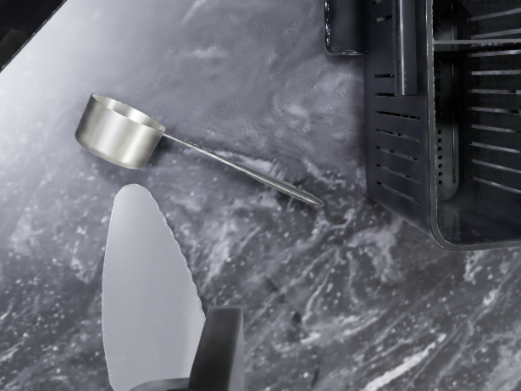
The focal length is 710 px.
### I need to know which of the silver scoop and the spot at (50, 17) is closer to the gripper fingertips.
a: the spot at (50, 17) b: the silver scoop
b

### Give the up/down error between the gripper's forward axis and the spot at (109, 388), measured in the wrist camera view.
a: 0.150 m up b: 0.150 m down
b

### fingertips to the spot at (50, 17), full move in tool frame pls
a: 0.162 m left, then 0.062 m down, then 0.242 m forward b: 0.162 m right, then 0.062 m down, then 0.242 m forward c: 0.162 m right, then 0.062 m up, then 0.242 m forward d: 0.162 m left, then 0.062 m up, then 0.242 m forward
d

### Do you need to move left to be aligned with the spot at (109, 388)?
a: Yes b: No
a

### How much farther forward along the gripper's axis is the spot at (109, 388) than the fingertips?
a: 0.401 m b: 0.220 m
b

